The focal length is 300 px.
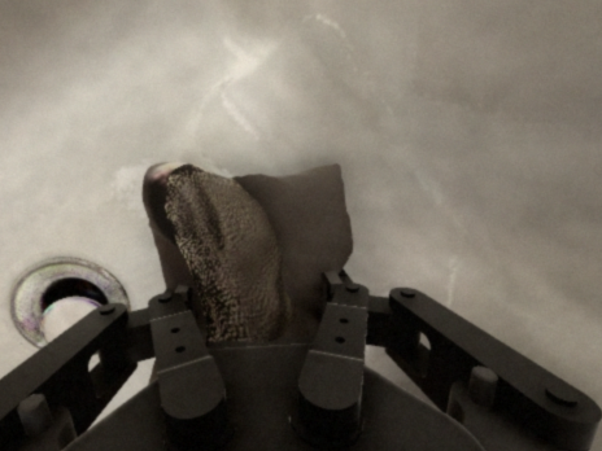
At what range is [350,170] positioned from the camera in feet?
0.54

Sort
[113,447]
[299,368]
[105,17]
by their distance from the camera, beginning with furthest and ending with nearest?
[105,17] → [299,368] → [113,447]

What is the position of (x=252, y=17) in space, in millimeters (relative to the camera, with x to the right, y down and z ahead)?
(-22, -88, 130)

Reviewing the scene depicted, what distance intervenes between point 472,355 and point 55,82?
0.567ft

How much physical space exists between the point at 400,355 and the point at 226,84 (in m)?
0.14

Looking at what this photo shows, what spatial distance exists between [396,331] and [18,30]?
0.16m

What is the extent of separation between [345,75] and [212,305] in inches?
4.33

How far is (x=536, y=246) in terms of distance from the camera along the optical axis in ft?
0.41

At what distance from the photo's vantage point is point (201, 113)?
0.15 meters

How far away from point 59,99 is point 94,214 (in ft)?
0.20

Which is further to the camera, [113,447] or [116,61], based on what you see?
[116,61]

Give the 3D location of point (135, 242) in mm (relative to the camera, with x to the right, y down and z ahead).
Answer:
(-97, 11, 164)

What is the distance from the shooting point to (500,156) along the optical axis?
0.351 ft

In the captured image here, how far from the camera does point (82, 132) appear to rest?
13.5cm

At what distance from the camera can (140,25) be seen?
118mm

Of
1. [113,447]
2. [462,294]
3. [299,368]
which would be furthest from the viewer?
[462,294]

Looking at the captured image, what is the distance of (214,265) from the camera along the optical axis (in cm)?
11.6

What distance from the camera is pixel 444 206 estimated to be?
0.15 m

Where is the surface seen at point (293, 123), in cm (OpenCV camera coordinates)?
(-0.5, -5.2, 15.8)

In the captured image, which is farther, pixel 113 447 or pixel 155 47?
pixel 155 47

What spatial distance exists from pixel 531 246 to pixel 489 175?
0.114ft

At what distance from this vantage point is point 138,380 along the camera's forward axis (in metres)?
0.18
